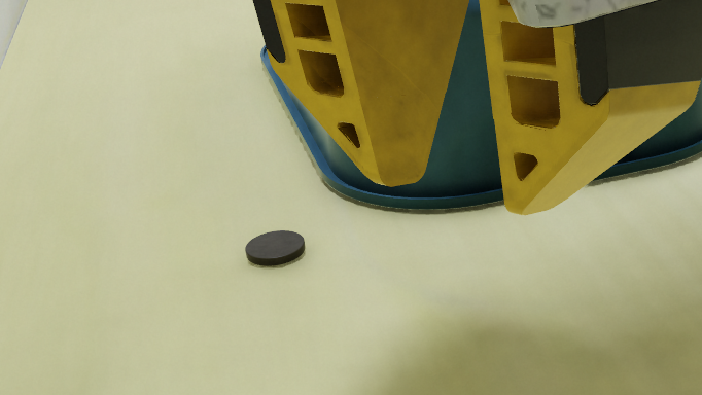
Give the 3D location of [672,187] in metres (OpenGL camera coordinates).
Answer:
(0.107, 0.003, -0.375)

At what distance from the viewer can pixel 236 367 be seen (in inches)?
12.16

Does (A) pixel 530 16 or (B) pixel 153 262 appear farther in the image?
(B) pixel 153 262

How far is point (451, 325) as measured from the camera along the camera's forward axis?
1.033 feet

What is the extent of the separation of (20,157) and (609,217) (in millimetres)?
248

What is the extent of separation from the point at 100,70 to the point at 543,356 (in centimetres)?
34.3

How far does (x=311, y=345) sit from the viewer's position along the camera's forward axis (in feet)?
1.03

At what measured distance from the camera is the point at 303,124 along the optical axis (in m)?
0.46

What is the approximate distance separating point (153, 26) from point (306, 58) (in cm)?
40.9

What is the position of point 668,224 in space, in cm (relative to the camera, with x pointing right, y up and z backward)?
(9.9, -0.8, -35.2)

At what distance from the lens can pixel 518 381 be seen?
0.29 m

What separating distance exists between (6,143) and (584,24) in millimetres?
354

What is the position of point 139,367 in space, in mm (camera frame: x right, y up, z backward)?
(-58, -47, -315)

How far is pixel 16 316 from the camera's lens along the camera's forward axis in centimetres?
35.0

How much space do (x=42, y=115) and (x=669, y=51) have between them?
1.212ft

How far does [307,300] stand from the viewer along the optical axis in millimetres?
337

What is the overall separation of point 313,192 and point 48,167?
121 mm

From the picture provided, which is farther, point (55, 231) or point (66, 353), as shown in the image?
point (55, 231)

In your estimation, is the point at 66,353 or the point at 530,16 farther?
the point at 66,353

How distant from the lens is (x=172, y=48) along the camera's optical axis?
23.21 inches

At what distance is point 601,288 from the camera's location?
0.32 m

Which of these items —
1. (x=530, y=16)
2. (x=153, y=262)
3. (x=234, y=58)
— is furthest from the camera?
(x=234, y=58)

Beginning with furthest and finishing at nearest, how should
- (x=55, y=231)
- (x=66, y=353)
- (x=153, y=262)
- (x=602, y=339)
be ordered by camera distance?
(x=55, y=231), (x=153, y=262), (x=66, y=353), (x=602, y=339)
